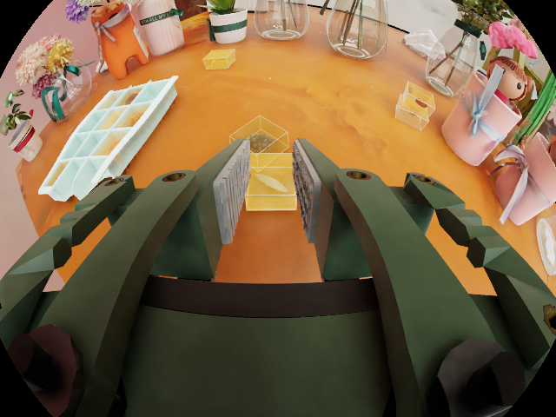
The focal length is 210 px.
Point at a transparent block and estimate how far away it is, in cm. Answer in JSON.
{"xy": [274, 170], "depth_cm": 11.5}
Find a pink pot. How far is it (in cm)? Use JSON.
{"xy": [486, 95], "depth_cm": 9.1}
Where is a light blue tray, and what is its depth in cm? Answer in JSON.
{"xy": [83, 175], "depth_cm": 11.7}
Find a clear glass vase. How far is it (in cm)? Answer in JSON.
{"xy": [351, 17], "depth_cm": 17.2}
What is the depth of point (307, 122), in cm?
16.1
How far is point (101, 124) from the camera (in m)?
0.147
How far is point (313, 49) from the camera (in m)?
0.237
